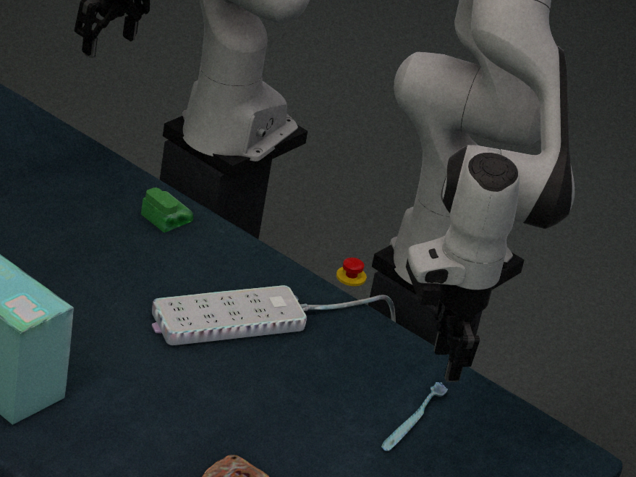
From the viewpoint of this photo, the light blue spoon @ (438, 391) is 322 centimetres away.
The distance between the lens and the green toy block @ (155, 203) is 346 centimetres.
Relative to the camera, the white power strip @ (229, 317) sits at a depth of 326 centimetres.
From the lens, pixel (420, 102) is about 326 centimetres away.
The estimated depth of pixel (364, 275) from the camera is 409 centimetres.
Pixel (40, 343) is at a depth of 296 centimetres.
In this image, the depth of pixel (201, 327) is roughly 322 centimetres.
